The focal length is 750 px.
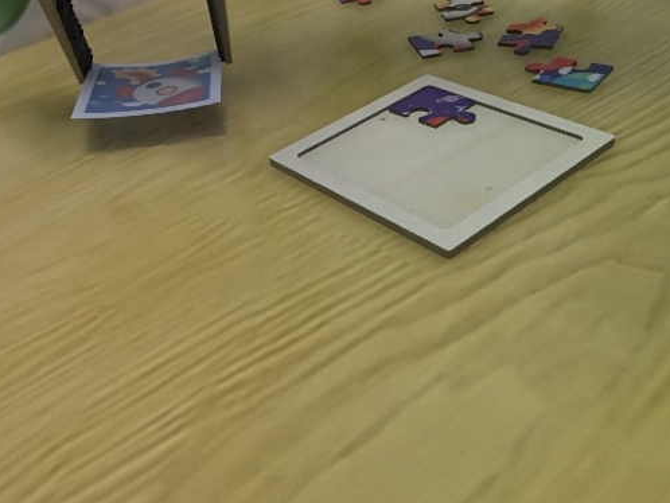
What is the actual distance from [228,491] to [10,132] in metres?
0.284

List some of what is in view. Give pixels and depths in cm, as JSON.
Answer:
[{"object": "white puzzle board", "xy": [471, 183], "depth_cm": 32.2}, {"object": "blue rocket picture card", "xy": [202, 75], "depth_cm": 40.0}]

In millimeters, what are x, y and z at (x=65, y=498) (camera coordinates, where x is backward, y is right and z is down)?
(-215, -79, 72)

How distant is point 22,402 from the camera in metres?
0.246

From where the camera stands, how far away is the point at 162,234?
0.318 m

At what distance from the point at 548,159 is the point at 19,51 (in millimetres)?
372

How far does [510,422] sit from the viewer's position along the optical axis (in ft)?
0.736

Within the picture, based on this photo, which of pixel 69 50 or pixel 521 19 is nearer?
pixel 69 50

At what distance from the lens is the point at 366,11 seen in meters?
0.503

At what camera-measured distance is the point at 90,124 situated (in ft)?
1.342

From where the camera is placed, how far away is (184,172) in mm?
357

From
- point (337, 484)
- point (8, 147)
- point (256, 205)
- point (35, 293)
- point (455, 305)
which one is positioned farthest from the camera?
point (8, 147)

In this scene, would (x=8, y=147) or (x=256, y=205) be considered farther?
(x=8, y=147)

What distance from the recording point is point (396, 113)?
1.236 feet

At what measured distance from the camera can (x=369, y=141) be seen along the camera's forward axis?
0.359m

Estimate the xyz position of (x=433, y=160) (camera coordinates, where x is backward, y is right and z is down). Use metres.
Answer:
(-0.340, 0.044, -0.041)

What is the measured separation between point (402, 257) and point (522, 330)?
0.186 feet

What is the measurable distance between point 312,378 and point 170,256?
0.094m
